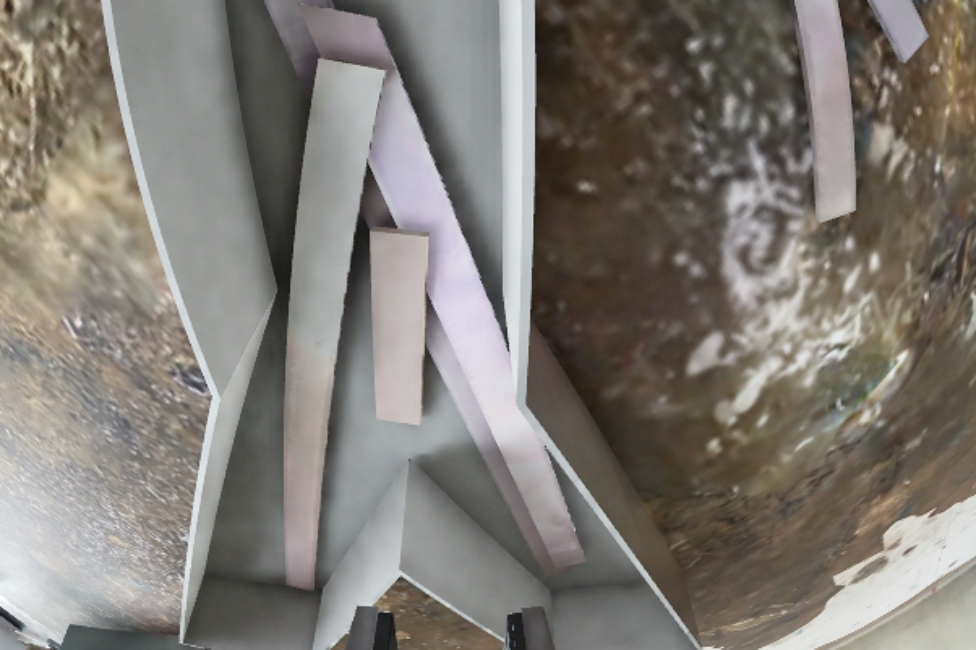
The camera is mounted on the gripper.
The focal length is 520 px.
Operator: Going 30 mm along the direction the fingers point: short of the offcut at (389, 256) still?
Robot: Yes.
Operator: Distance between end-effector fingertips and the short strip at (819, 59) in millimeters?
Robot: Around 174 mm.
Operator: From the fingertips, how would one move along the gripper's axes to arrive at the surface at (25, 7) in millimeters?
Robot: Left: 130 mm, up: 154 mm and forward: 56 mm.
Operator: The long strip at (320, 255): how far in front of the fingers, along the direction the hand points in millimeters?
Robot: Around 67 mm.
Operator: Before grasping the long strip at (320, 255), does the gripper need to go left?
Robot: Yes.
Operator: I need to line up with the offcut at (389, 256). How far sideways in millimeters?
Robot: Left: 16 mm.
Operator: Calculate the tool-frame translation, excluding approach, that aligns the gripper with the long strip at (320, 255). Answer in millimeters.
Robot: Left: 35 mm and up: 68 mm.
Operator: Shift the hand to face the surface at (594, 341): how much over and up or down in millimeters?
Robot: Right: 46 mm and up: 36 mm.
